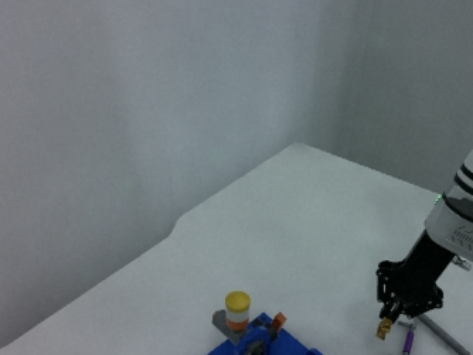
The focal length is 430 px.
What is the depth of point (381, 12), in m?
0.970
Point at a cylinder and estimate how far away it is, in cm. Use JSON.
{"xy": [217, 323], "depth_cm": 53.9}
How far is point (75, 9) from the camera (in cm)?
52.6
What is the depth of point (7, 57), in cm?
48.4
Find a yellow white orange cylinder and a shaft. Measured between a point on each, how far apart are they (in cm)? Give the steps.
Yellow white orange cylinder: at (235, 311), depth ≈ 48.9 cm
Shaft: at (451, 341), depth ≈ 60.2 cm
Gap across the image ≈ 30.2 cm
Depth gap = 60.2 − 48.9 = 11.3 cm
Straight-line distance = √(gap across the image² + depth gap²) = √(30.2² + 11.3²) = 32.2 cm
